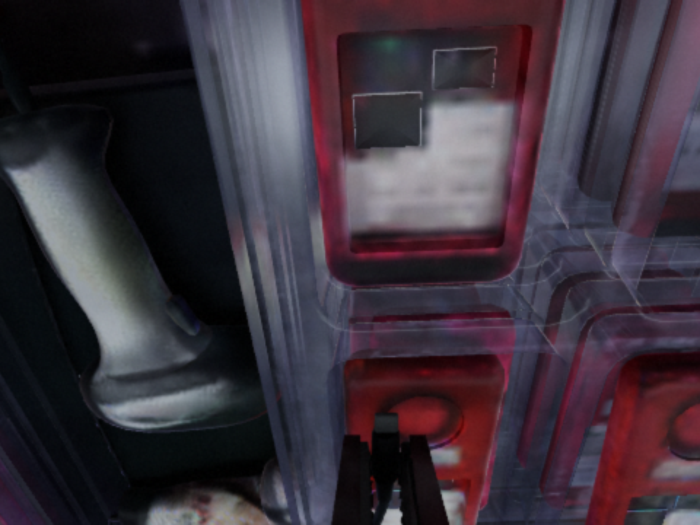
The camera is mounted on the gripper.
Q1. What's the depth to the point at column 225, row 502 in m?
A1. 0.268

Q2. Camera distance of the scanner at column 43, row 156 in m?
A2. 0.162

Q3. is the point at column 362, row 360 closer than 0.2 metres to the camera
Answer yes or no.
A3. yes

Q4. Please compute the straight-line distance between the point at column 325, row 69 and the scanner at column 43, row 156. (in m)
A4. 0.126

